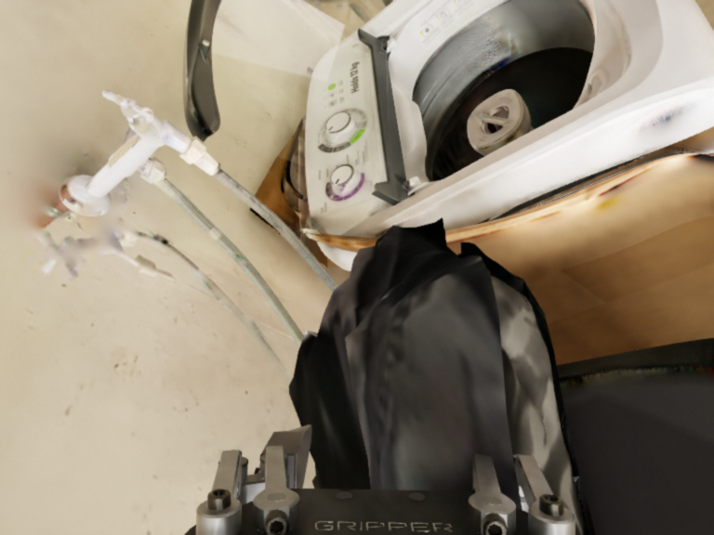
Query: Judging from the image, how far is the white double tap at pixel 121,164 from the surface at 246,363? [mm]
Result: About 329 mm
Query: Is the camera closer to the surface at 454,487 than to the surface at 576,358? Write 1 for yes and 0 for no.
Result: 1
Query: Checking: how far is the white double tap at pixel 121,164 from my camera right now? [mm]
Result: About 577 mm
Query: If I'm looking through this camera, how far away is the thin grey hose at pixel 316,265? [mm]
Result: About 707 mm
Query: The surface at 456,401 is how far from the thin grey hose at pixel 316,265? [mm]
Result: About 565 mm
